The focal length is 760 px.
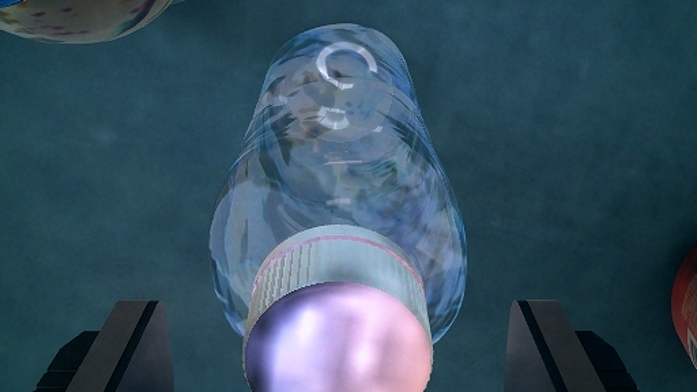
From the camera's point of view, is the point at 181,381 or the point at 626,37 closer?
the point at 626,37

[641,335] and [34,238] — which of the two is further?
[641,335]

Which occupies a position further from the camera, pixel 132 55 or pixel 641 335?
pixel 641 335

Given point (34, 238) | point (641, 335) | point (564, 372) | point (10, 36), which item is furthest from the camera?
point (641, 335)

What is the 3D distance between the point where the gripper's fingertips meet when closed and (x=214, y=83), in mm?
180

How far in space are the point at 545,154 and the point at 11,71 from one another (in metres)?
0.204

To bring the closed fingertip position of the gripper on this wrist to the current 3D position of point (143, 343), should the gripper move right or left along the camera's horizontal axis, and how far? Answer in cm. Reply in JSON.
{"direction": "left", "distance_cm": 2.9}

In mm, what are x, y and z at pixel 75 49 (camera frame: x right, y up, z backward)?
(-100, 54, -281)

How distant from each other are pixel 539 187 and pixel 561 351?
201mm

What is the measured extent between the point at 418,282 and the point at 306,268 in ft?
0.076

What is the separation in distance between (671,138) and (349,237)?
8.17 inches

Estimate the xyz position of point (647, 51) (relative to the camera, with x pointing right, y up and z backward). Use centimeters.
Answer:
(11.1, 5.4, -28.3)

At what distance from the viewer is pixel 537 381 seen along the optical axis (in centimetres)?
11.0

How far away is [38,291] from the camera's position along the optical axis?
0.319 m

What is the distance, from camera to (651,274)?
12.53 inches

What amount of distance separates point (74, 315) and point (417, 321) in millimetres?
240

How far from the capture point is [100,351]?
109 millimetres

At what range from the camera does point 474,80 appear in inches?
11.28

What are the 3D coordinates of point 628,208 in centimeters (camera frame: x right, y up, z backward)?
(11.2, -0.5, -30.7)

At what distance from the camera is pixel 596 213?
0.308 meters

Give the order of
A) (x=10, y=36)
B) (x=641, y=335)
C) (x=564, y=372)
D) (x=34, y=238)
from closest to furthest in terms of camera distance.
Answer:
(x=564, y=372) < (x=10, y=36) < (x=34, y=238) < (x=641, y=335)

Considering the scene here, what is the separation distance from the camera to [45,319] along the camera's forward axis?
0.324 meters

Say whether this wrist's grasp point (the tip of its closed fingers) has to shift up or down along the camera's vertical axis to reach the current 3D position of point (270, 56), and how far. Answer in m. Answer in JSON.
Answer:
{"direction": "up", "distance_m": 0.078}

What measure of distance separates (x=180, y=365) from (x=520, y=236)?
0.156 meters

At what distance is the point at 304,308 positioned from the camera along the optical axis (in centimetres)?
12.0

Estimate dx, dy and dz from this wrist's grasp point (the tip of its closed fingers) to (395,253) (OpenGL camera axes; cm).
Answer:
(1.0, 1.6, -0.7)

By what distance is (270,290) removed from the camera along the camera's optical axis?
125 mm
